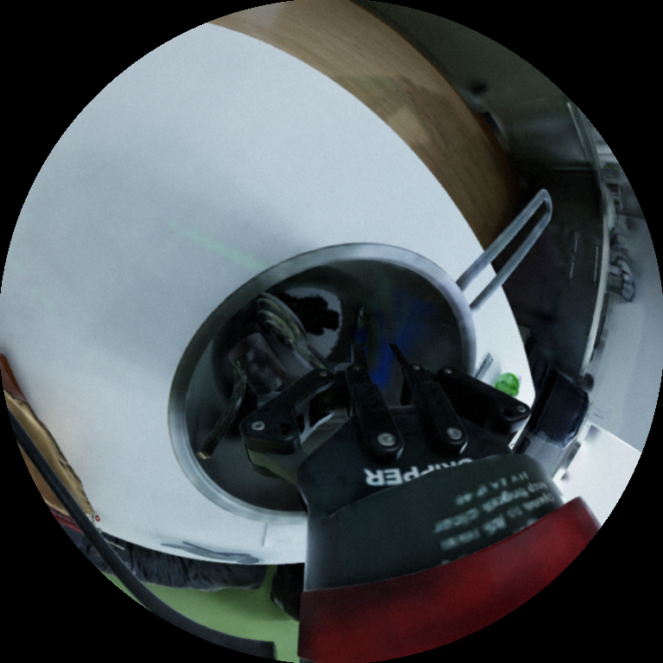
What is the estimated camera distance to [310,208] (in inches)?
6.42

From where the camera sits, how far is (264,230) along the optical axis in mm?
156

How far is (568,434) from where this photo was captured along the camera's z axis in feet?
2.23

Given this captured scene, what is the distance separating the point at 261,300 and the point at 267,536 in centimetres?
39.6

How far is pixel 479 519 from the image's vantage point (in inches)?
0.89

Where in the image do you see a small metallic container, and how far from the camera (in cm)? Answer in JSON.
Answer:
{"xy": [247, 359], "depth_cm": 14.6}

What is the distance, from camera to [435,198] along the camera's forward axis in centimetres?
20.3

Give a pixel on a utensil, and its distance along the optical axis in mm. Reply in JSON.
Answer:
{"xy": [285, 321], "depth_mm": 175}

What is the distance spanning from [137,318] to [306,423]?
0.502ft

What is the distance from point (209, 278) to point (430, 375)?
164mm

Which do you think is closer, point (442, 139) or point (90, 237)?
point (90, 237)

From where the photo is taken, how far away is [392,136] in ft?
0.54

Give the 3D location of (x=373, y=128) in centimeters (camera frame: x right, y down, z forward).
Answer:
(4.0, -19.2, 15.5)

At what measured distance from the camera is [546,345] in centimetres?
102.7

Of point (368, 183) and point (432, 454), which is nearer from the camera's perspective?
point (432, 454)

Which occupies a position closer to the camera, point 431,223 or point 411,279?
point 411,279

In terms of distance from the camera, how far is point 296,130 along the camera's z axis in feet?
0.44

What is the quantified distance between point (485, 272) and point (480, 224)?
1.42m

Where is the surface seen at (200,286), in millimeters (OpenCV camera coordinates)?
(-97, -34, 150)
